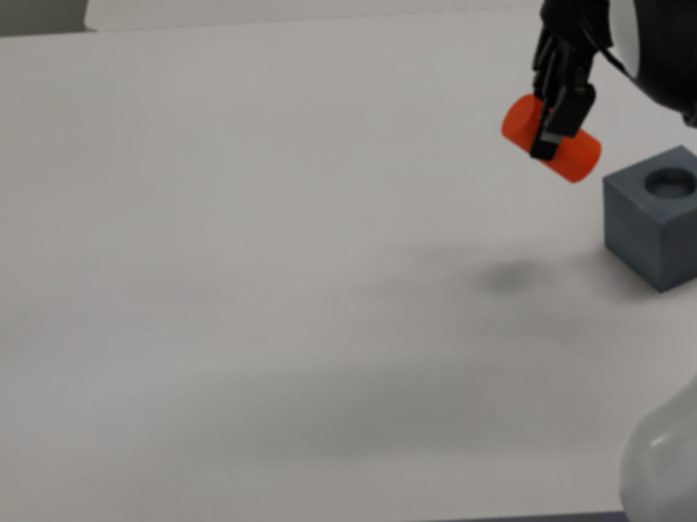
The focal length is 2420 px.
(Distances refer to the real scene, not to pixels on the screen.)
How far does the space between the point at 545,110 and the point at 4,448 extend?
549 mm

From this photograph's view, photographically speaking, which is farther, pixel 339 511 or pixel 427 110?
pixel 427 110

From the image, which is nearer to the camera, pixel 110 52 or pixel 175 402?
pixel 175 402

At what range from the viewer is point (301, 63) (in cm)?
254.0

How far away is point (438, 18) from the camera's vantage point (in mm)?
2590

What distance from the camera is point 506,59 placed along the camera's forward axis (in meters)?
2.513

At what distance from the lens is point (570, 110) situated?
205.5 cm

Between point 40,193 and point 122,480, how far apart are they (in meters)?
0.445

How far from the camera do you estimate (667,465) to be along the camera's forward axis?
1604 millimetres

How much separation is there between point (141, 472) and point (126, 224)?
0.361m

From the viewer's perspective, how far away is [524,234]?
226.5cm

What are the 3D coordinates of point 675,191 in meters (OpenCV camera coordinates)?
(0.298, -0.063, 2.191)

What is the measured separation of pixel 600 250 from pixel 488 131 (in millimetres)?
230

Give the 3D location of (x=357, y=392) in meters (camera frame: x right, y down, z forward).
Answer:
(0.008, 0.114, 2.101)

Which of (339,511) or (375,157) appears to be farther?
(375,157)

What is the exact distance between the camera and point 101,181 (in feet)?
7.858

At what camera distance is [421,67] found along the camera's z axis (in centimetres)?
251.4

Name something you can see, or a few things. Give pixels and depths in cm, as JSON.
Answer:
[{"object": "grey block", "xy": [662, 224], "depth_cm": 213.0}]
